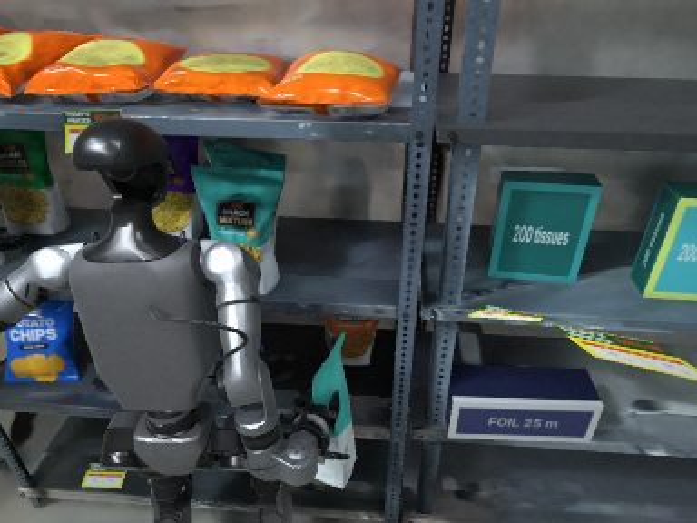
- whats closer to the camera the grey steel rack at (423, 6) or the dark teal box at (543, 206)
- The grey steel rack.
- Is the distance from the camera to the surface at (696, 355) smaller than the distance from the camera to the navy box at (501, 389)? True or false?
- False.
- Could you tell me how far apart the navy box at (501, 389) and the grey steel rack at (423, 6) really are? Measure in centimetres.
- About 84.4 centimeters.
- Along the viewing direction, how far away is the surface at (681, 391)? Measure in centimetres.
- About 133.6 centimeters.
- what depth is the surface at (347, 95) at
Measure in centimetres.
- About 83.2 centimeters.
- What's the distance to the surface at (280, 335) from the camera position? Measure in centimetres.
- About 154.4 centimeters.
